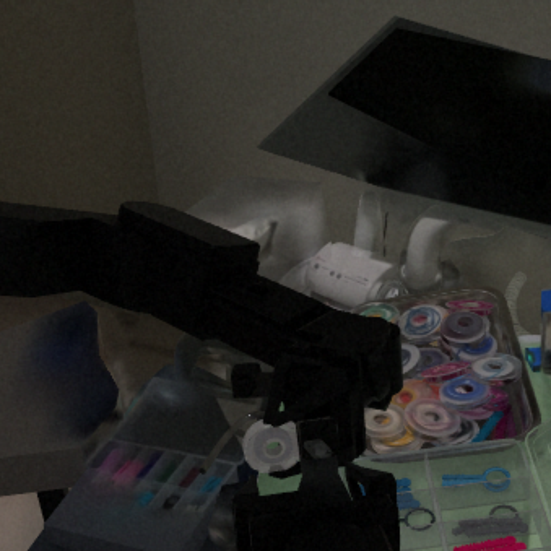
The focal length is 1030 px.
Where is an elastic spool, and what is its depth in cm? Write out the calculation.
Position in the image: (444, 421)
Edge pixels: (405, 411), (459, 429)
Size in the image = √((459 - 405)² + (429 - 411)²) = 57 px
Actual size ≈ 5.9 cm
Depth = focal length · actual size / size in the image = 1030 · 5.9 / 57 = 106.6 cm
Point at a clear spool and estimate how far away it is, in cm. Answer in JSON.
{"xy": [275, 464], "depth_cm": 85.4}
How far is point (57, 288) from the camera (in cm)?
112.1
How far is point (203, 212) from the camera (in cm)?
184.9
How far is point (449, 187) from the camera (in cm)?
152.5
